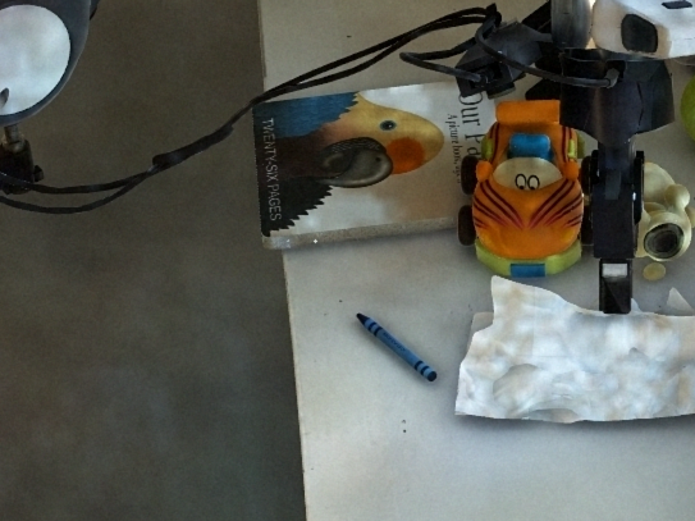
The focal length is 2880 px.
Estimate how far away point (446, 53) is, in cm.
189.3
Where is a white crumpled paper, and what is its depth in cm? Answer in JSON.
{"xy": [631, 368], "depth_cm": 194.2}
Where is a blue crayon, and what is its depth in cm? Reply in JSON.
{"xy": [402, 351], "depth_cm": 198.1}
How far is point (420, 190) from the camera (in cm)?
210.0
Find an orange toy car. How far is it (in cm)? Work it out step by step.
Location: (533, 191)
Endpoints: (524, 101), (524, 277)
Size in pixels = 277 - 101 = 176 px
Actual size ≈ 12.7 cm
Distance = focal length × actual size / size in pixels = 2880 × 12.7 / 176 = 207.8 cm
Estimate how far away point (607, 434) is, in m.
1.913
